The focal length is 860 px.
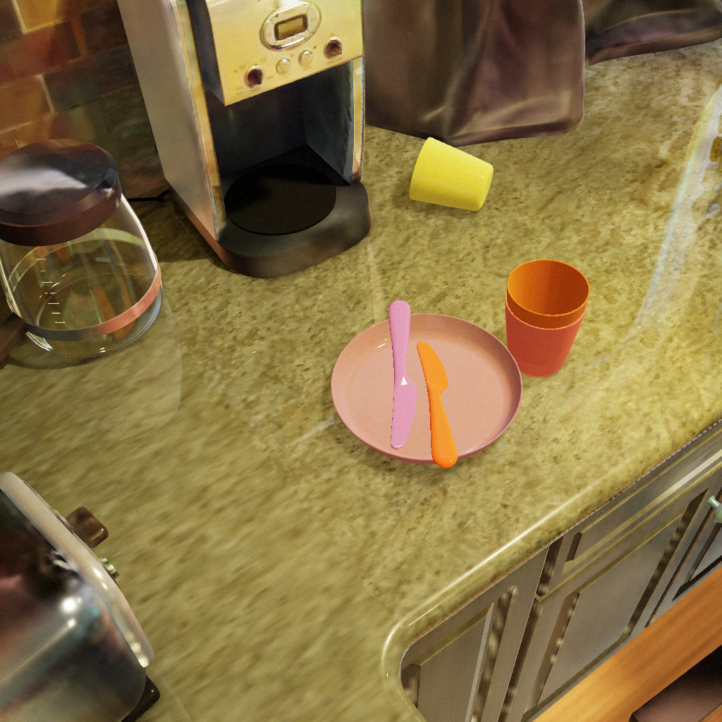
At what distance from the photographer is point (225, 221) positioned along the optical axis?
954 mm

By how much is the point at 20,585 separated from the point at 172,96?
0.53 metres

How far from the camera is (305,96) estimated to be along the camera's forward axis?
103.3cm

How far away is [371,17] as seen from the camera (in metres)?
1.07

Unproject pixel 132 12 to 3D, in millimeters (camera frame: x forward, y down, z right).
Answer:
(857, -349, -228)

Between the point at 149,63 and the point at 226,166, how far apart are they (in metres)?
0.19

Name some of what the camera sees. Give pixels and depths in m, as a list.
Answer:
- glass carafe (87, 311): 0.839 m
- red cup (534, 341): 0.806 m
- orange plastic cup (563, 284): 0.832 m
- plastic knife (444, 440): 0.780 m
- yellow plastic cup (449, 180): 0.996 m
- carafe lid (54, 195): 0.784 m

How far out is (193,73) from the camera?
0.80 metres

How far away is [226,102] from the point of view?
2.627ft

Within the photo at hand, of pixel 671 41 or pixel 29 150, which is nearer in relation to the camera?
pixel 29 150

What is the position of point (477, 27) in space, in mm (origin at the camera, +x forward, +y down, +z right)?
(1072, -418, 146)

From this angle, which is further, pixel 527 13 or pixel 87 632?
pixel 527 13

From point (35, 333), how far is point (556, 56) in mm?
737

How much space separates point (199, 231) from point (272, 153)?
0.464 feet

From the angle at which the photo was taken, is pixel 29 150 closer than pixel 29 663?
No

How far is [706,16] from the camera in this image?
1.27m

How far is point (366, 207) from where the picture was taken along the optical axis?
3.311ft

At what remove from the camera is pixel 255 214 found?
3.279 feet
